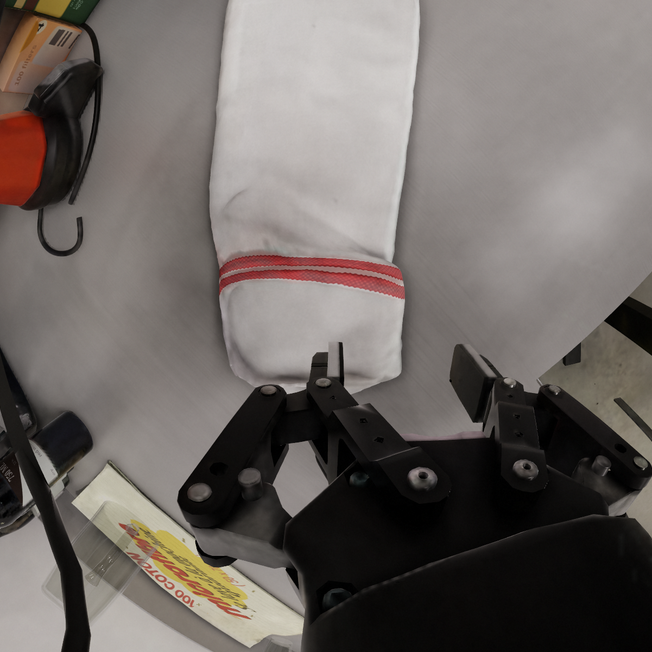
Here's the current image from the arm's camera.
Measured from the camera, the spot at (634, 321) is 559 mm away.
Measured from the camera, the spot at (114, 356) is 346 mm away.
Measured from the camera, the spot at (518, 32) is 163 mm away.
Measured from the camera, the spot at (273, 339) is 273 mm away.
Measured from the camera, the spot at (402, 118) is 202 mm away.
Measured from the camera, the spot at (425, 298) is 250 mm away.
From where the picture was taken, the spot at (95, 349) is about 352 mm away.
